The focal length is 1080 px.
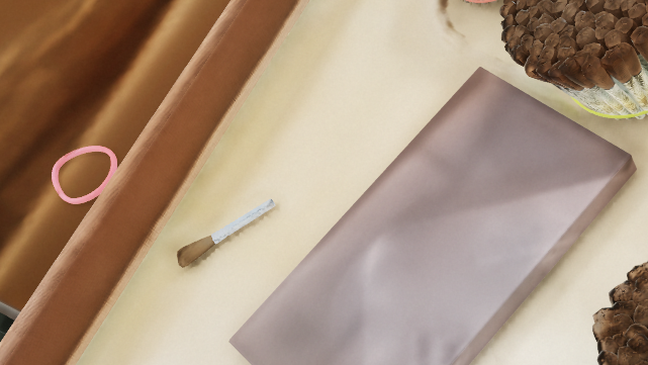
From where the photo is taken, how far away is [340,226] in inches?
20.37

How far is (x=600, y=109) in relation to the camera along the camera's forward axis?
0.488 metres

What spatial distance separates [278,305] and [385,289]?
55 mm

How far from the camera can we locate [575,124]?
0.485m

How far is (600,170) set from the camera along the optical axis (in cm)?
46.7

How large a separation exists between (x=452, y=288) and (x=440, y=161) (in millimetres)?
69

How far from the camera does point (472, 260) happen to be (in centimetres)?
47.4

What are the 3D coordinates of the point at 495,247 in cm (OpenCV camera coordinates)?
(7.6, 2.9, 47.2)

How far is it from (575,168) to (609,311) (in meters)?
0.107

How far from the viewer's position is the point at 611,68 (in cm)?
44.2

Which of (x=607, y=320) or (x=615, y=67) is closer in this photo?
(x=607, y=320)

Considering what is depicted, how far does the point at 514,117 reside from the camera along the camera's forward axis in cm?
50.3

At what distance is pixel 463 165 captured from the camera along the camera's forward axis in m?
0.503

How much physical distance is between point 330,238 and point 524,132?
4.14 inches

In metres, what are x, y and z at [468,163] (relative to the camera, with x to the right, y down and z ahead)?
(0.068, -0.009, 0.502)

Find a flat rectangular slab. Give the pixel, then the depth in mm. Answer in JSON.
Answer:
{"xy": [513, 180], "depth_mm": 486}

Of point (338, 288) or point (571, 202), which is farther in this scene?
point (338, 288)

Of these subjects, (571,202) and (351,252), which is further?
(351,252)
